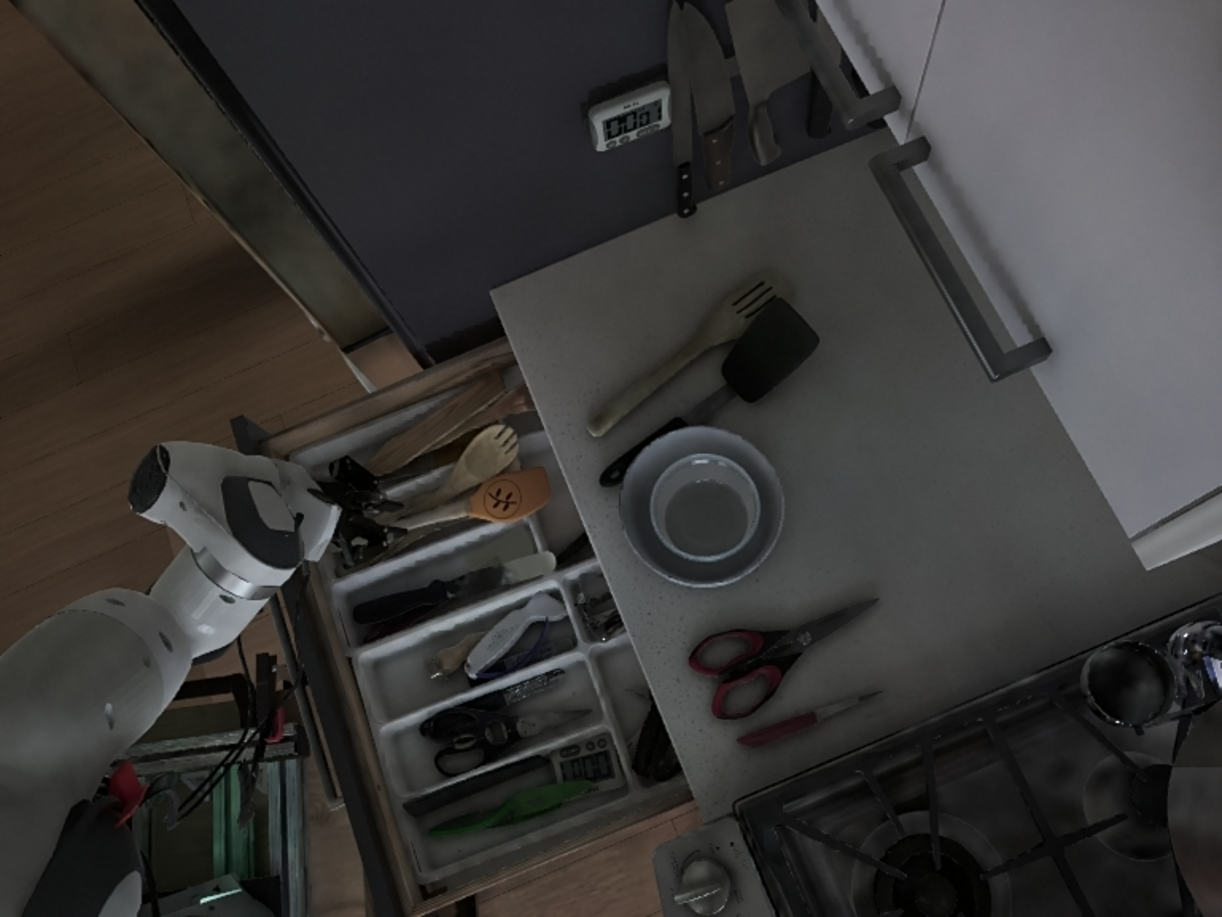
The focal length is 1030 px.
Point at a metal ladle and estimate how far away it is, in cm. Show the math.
Location: (1141, 690)
Edges: (1102, 719), (1169, 662)
Size in the image = sqrt((1169 - 1102)**2 + (719 - 662)**2) = 88 px
Real size ~ 5.8 cm
Depth = focal length * real size / size in the image = 1030 * 5.8 / 88 = 67.9 cm
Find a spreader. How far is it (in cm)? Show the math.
Location: (377, 607)
Edges: (353, 616), (555, 558)
Size in the image = sqrt((555 - 353)**2 + (616 - 558)**2) = 210 px
Real size ~ 27.5 cm
Depth = focal length * real size / size in the image = 1030 * 27.5 / 210 = 134.9 cm
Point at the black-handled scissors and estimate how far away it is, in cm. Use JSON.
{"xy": [538, 723], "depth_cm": 126.6}
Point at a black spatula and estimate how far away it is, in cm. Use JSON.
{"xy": [782, 351], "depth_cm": 116.7}
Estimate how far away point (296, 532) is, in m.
1.01
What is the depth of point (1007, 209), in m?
0.60
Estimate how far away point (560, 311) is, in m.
1.26
